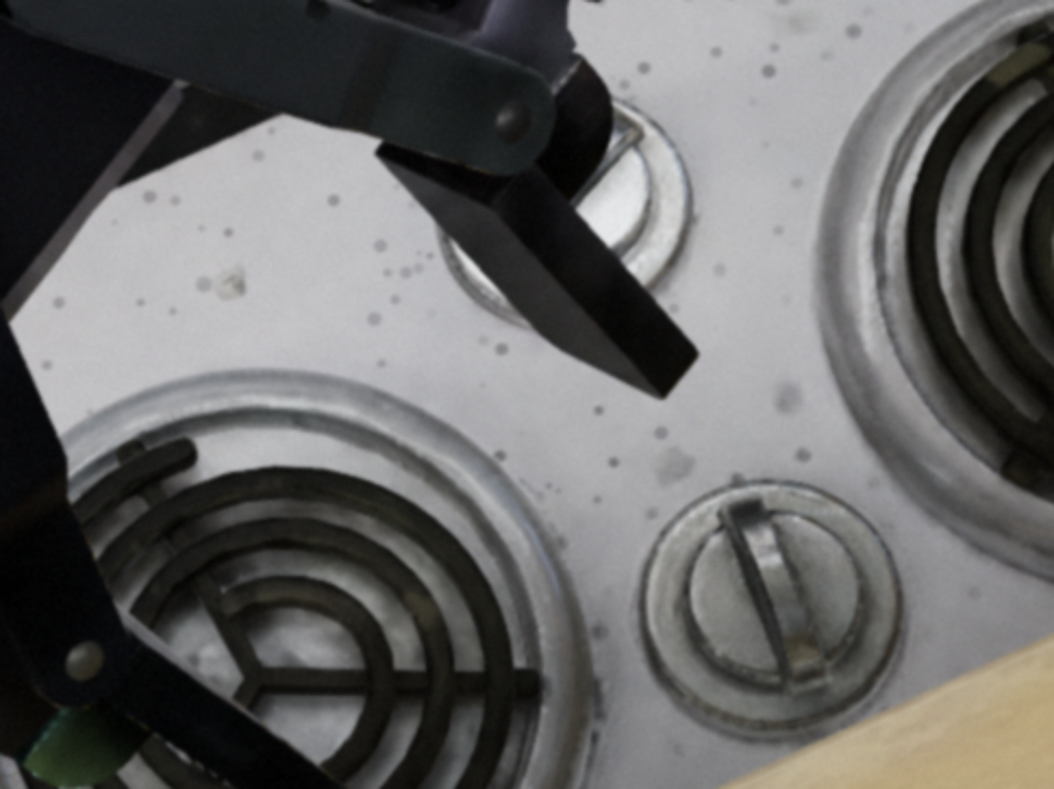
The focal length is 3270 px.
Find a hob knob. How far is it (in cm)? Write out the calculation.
Pixel: (742, 581)
Opposite edges: (693, 558), (853, 638)
Size in pixels = sqrt((853 - 693)**2 + (638 - 558)**2) = 179 px
Real size ~ 3.5 cm
Depth = focal length * real size / size in pixels = 3270 * 3.5 / 179 = 63.9 cm
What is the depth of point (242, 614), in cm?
65.9
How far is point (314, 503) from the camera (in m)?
0.673
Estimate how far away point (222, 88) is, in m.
0.292
